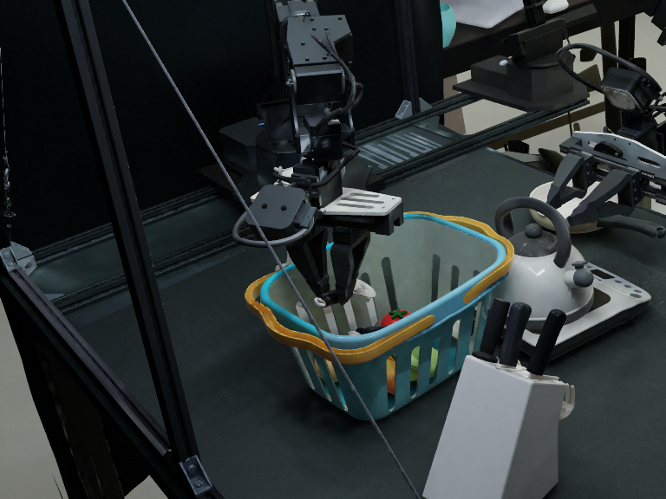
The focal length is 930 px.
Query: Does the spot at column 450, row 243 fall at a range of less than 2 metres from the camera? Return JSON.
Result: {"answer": true}
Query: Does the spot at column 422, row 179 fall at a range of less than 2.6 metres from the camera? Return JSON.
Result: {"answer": true}
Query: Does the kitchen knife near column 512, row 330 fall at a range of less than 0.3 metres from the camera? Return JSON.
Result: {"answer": false}
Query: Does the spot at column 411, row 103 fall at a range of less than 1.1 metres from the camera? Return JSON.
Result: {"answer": false}
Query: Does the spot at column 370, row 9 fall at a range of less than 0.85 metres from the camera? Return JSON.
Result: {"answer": false}
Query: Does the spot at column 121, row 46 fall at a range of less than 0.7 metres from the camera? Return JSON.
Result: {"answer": false}
